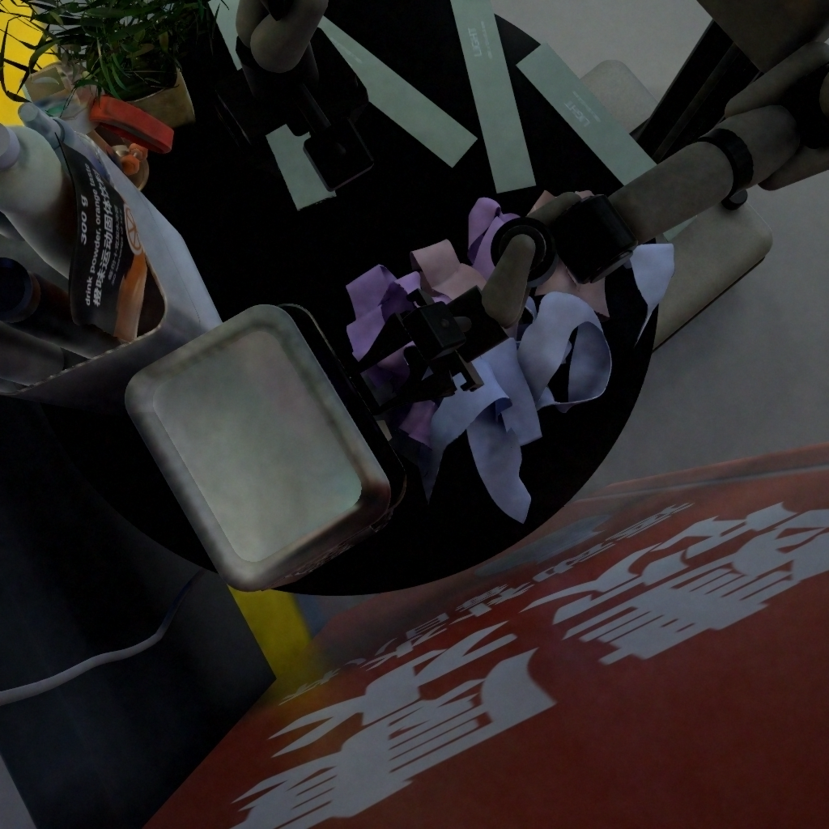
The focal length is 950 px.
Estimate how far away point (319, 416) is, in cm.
83.6
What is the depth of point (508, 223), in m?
0.842
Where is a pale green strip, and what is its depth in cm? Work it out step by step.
Pixel: (510, 140)
Edge pixels: (473, 97), (512, 88)
Apparent size = √((512 − 473)² + (97 − 88)²) = 40 px
Real size ≈ 5.0 cm
Depth = focal length × real size ÷ apparent size = 950 × 5.0 ÷ 40 = 118.8 cm
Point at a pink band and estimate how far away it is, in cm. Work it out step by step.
Pixel: (435, 257)
Edge pixels: (430, 286), (458, 259)
Apparent size = √((458 − 430)² + (286 − 259)²) = 39 px
Real size ≈ 4.4 cm
Depth = focal length × real size ÷ apparent size = 950 × 4.4 ÷ 39 = 107.2 cm
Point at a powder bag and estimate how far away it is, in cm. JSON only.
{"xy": [117, 307], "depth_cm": 80.9}
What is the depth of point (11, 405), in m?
1.097
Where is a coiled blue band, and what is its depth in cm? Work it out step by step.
Pixel: (546, 358)
Edge pixels: (542, 297), (581, 403)
Apparent size = √((581 − 542)² + (403 − 297)²) = 113 px
Real size ≈ 13.3 cm
Depth = focal length × real size ÷ apparent size = 950 × 13.3 ÷ 113 = 111.8 cm
